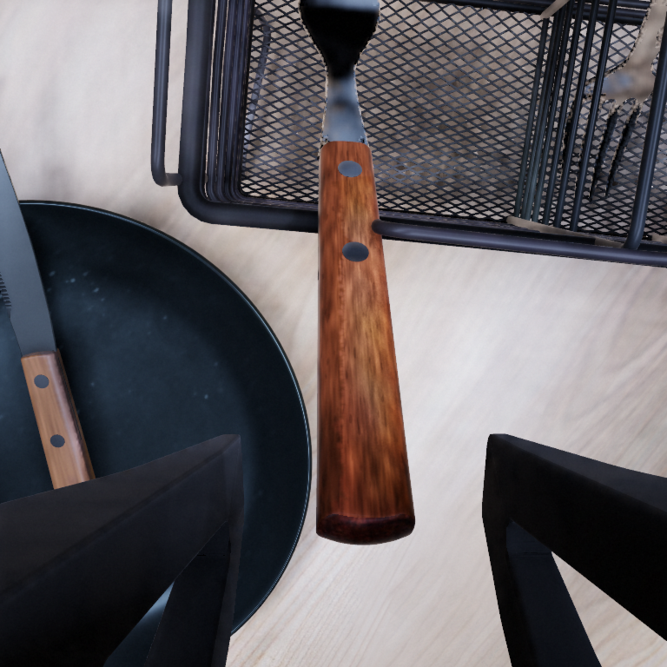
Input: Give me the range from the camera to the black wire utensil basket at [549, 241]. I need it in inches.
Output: 6.1 in, roughly.
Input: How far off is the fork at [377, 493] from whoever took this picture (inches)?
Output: I'd estimate 4.8 in.
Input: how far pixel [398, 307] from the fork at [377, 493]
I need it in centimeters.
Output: It comes to 19.4 cm.
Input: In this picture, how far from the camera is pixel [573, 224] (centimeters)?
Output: Estimated at 20.3 cm.
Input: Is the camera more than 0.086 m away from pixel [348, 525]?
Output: Yes.
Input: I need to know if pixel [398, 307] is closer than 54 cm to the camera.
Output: Yes.
